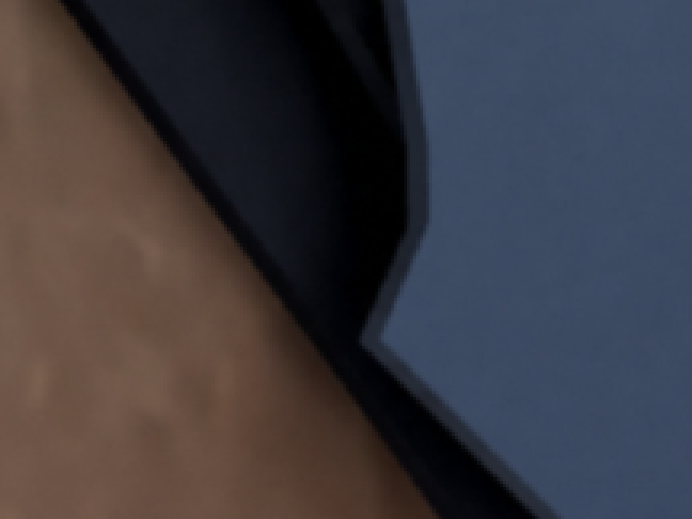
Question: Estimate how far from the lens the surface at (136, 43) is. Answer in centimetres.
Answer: 30.3

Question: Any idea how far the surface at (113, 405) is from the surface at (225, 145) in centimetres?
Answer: 2.4

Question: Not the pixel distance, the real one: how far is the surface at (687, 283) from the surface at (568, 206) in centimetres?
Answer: 1.4

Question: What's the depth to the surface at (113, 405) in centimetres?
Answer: 29.8

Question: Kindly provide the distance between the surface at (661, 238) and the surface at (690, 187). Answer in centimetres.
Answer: 0.6

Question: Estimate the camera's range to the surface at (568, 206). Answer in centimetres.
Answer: 31.1

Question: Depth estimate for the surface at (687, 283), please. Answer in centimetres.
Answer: 31.9

